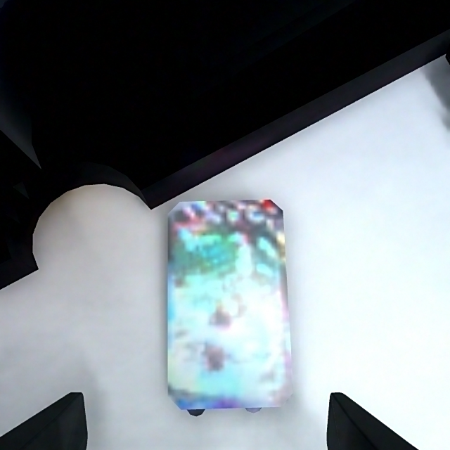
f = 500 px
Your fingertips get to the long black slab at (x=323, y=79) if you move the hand 38mm right, 71mm up and 81mm forward.
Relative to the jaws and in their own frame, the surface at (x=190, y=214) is 7mm left, 30mm up and 60mm forward.
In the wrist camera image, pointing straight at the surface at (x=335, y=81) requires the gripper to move up.
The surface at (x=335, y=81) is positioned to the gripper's right.
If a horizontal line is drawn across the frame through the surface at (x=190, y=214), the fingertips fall below it.
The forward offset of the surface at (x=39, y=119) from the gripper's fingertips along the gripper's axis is 69mm.
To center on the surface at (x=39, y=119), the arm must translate left.
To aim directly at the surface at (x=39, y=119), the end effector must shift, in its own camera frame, up.
